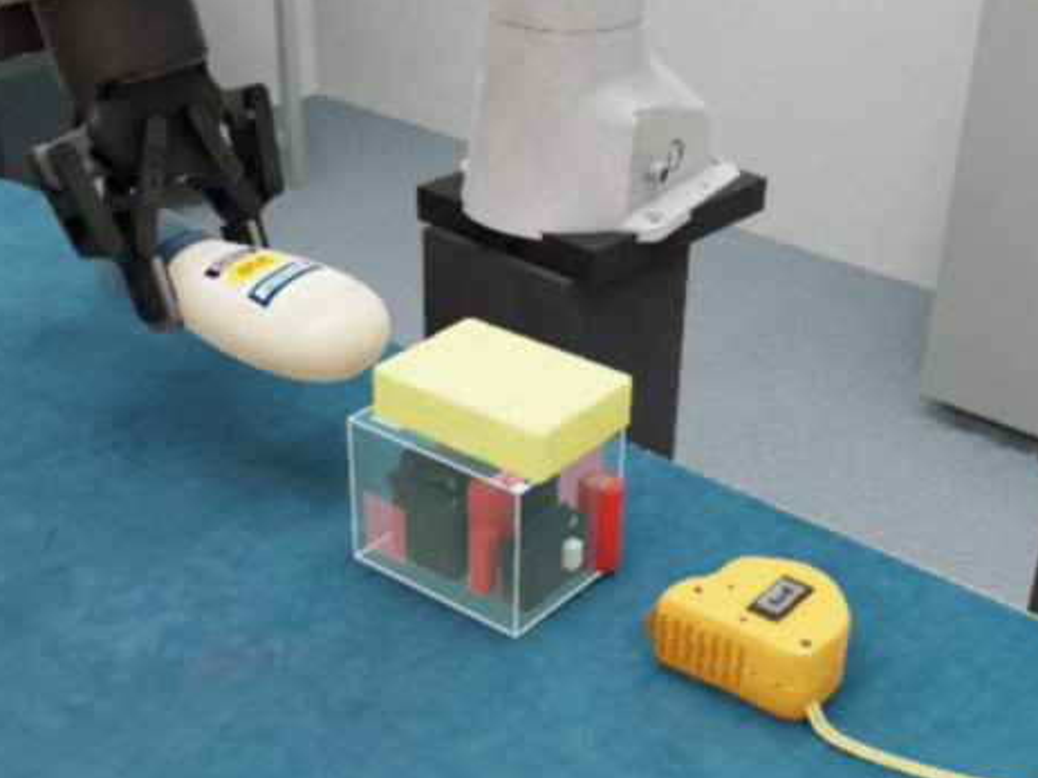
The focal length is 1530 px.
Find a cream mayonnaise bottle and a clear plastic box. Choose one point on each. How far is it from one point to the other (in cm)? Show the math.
Cream mayonnaise bottle: at (292, 306), depth ≈ 73.4 cm
Clear plastic box: at (453, 532), depth ≈ 69.5 cm
Difference across the image ≈ 13.3 cm
Depth difference = 73.4 - 69.5 = 3.9 cm
Total distance = √(difference across the image² + depth difference²) = √(13.3² + 3.9²) = 13.9 cm
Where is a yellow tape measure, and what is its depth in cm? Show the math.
Position in the image: (783, 640)
Edges: (673, 585), (842, 663)
Size in the image = √((842 - 673)² + (663 - 585)²) = 186 px
True size ≈ 8.0 cm
Distance = focal length × true size / size in the image = 1530 × 8.0 / 186 = 65.8 cm
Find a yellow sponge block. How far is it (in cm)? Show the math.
Position in the image: (512, 393)
Edges: (388, 358), (607, 438)
Size in the image = √((607 - 388)² + (438 - 358)²) = 233 px
True size ≈ 10.7 cm
Distance = focal length × true size / size in the image = 1530 × 10.7 / 233 = 70.3 cm
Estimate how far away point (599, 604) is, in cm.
72.5
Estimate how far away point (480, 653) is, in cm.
68.9
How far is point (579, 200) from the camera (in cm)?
104.8
